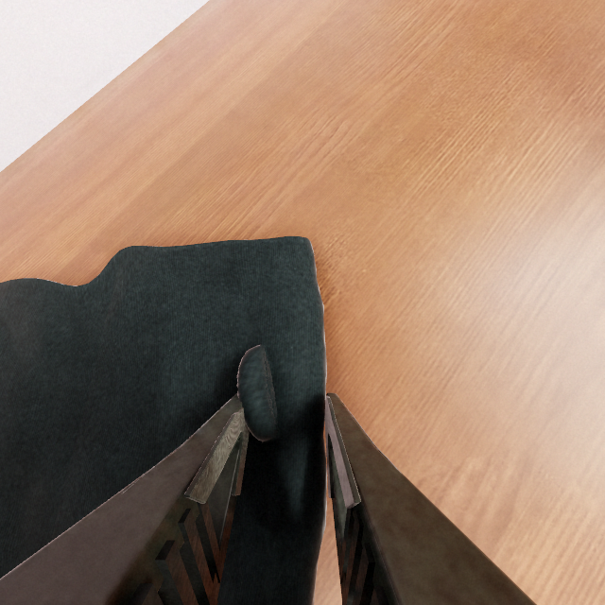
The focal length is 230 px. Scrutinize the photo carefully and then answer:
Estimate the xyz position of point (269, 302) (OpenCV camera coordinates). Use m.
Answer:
(-0.015, 0.000, 0.102)

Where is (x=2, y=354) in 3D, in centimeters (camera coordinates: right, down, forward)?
(-16.5, 2.8, 12.6)

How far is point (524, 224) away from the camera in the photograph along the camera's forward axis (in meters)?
0.120

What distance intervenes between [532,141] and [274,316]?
0.181 m

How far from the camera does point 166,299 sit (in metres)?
0.119

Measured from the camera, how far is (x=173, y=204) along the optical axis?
16.2 centimetres

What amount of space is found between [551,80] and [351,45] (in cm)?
14.2

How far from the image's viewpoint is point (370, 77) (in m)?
0.170

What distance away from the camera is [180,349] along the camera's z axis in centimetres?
10.8

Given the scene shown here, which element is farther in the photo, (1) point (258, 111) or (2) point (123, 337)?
(1) point (258, 111)

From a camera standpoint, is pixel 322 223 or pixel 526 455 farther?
pixel 322 223

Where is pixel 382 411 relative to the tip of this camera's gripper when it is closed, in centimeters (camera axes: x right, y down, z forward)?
(4.2, 0.9, 1.5)

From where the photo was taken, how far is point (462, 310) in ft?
0.366

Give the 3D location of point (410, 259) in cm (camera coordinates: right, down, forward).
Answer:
(5.8, -2.3, 12.3)

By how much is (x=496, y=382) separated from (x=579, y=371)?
0.108ft

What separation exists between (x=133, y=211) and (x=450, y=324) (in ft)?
0.709

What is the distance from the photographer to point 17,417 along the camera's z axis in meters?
0.112

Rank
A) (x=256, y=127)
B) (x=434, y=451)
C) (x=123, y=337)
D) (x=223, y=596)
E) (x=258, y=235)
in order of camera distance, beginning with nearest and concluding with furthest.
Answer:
(x=223, y=596)
(x=434, y=451)
(x=123, y=337)
(x=258, y=235)
(x=256, y=127)

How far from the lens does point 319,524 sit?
78 mm

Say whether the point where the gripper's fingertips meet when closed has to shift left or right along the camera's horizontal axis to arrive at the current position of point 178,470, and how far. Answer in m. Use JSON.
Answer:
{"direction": "left", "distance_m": 0.019}

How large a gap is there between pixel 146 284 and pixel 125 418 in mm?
66

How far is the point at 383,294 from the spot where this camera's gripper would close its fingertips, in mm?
73

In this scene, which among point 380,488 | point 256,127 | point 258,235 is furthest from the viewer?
point 256,127

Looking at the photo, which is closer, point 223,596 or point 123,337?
point 223,596

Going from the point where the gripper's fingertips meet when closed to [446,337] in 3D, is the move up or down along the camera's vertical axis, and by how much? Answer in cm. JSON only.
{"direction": "up", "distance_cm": 2.3}

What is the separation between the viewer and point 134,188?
0.173m

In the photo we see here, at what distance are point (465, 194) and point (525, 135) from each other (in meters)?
0.054
